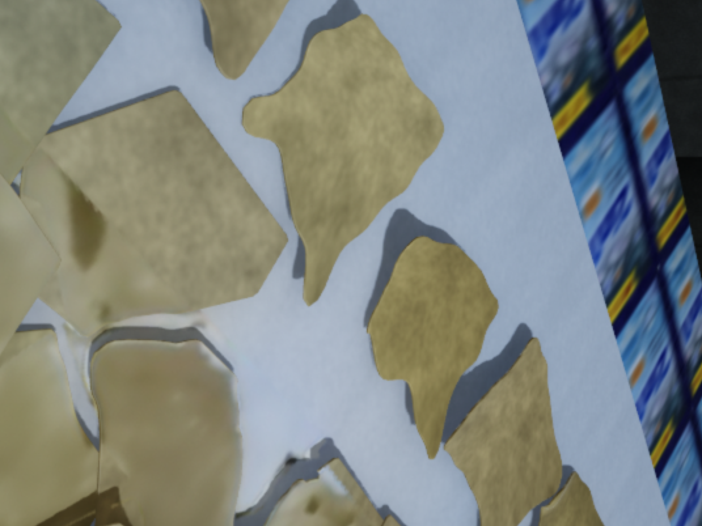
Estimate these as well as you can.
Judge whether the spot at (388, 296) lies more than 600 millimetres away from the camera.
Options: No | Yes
No

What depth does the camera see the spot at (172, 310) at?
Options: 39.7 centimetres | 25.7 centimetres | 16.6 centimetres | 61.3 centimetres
25.7 centimetres

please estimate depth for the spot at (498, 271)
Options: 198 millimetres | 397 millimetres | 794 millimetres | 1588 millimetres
397 millimetres

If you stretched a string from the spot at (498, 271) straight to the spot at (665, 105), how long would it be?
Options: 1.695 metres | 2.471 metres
1.695 metres

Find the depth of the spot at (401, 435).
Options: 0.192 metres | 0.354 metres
0.354 metres

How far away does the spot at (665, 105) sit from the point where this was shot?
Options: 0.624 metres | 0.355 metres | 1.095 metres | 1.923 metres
1.923 metres

